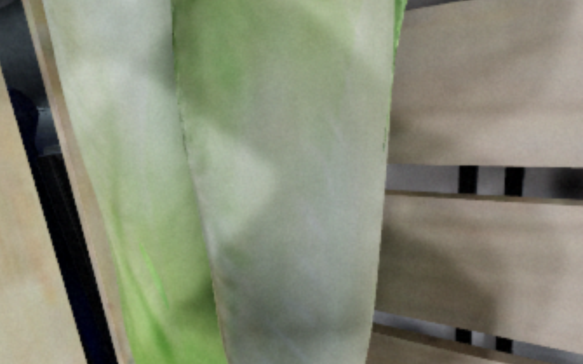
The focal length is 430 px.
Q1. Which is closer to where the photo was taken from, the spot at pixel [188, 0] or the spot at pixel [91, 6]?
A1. The spot at pixel [188, 0].

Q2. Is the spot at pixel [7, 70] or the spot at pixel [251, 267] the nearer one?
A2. The spot at pixel [251, 267].

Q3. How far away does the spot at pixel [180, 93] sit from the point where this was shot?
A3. Approximately 15.1 centimeters.

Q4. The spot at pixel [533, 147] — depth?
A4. Approximately 16.0 centimeters.

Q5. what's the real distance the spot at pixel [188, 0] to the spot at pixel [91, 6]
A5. Approximately 5.2 centimeters.

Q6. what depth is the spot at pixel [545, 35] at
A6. Approximately 15.1 centimeters.

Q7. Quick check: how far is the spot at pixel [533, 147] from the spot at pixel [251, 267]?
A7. Approximately 11.3 centimeters.

